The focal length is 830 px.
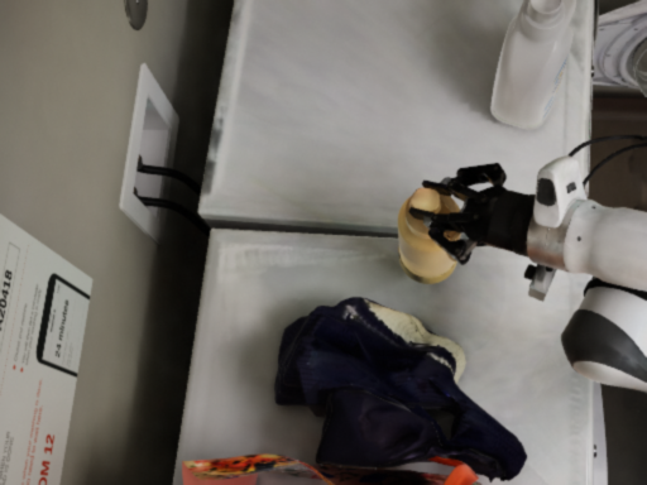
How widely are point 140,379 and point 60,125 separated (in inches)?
22.37

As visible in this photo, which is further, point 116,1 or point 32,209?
point 116,1

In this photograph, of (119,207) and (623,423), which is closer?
(119,207)

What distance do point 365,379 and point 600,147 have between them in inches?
67.04

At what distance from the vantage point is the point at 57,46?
46.49 inches

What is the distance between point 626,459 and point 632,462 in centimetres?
1.9

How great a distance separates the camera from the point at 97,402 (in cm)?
136.9

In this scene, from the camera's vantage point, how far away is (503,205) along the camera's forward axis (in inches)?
39.38

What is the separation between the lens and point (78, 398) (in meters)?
1.294

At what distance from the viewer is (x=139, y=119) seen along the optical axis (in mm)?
1500

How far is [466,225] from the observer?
3.426 feet

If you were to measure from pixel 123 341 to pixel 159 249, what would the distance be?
0.245 metres

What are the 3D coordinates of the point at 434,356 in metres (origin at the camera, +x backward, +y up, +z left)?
(-1.232, -0.169, -0.164)

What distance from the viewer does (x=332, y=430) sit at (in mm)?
1142

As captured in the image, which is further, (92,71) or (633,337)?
(92,71)

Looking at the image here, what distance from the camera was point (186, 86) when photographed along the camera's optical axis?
1793mm

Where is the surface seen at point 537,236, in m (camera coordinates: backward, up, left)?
(-0.960, 0.007, -0.248)
